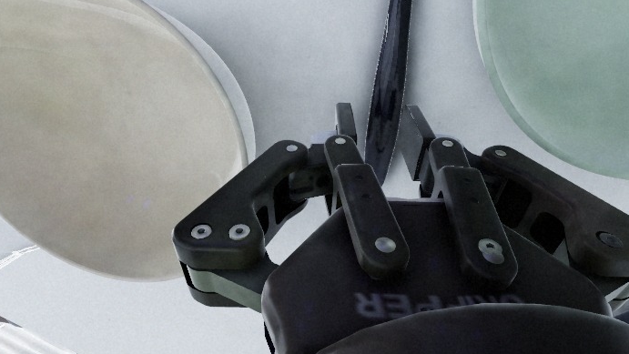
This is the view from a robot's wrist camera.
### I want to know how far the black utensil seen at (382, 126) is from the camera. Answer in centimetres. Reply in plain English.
The distance from the camera to the black utensil seen at (382, 126) is 18.7 cm.

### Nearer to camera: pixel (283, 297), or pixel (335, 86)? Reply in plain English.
Of the two, pixel (283, 297) and pixel (335, 86), the one nearest the camera is pixel (283, 297).

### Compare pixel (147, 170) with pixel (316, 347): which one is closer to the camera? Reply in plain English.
In the depth comparison of pixel (147, 170) and pixel (316, 347), the closer one is pixel (316, 347).

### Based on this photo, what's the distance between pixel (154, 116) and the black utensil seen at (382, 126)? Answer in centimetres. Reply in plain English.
Going straight from pixel (154, 116) to the black utensil seen at (382, 126) covers 14.9 cm.

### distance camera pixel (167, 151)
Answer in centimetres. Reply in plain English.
From the lens, pixel (167, 151) is about 22.8 cm away.

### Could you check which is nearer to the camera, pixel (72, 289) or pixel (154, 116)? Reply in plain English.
Looking at pixel (72, 289) and pixel (154, 116), the camera sits closer to pixel (154, 116).

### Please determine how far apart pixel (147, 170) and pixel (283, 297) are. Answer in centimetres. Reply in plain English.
As the crow flies, pixel (147, 170) to pixel (283, 297) is 19.4 cm.

